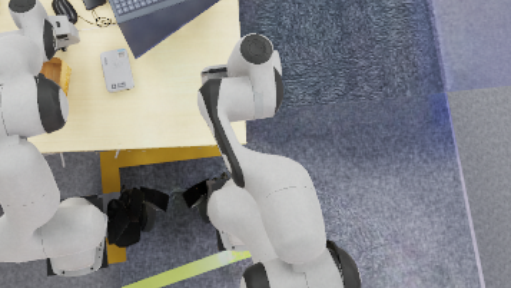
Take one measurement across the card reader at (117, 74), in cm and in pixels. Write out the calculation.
Physical span ≈ 13.6 cm
Edge pixels: (113, 50), (121, 91)
Span in pixels = √((121 - 113)² + (91 - 50)²) = 42 px
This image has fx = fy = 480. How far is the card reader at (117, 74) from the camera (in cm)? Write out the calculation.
Depth = focal length · physical span / span in pixels = 480 · 13.6 / 42 = 155.4 cm
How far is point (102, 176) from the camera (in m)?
2.189
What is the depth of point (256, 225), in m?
1.061
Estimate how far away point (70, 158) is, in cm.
218.7
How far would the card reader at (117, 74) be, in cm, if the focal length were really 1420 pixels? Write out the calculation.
Depth = focal length · physical span / span in pixels = 1420 · 13.6 / 42 = 459.8 cm
